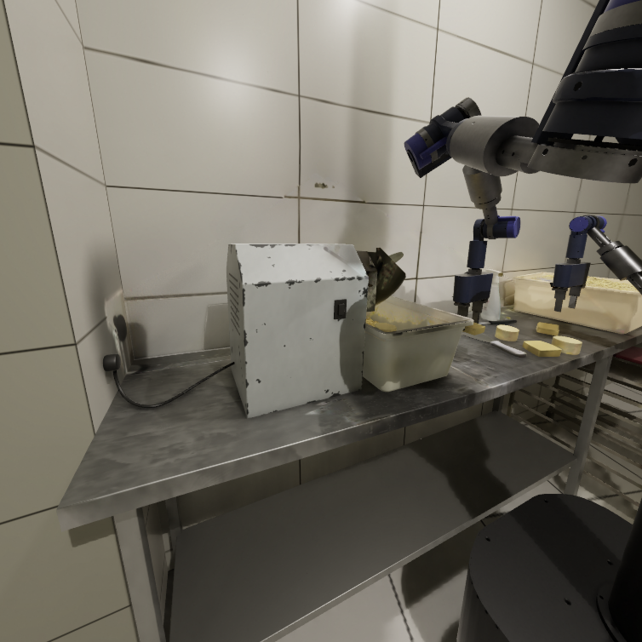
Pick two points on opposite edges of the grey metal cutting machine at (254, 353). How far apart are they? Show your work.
Real size ≈ 37.1 cm
Edges: (254, 243), (254, 417)
Apparent size = 417 - 243 = 174 px
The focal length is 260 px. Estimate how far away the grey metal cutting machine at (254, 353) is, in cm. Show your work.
Distance = focal length * real size / apparent size = 260 * 37.1 / 174 = 55.4 cm
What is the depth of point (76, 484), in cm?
40.4
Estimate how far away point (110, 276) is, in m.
0.67
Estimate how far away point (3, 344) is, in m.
0.43
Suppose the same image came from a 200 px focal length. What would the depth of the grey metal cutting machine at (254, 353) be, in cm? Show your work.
Distance = focal length * real size / apparent size = 200 * 37.1 / 174 = 42.6 cm
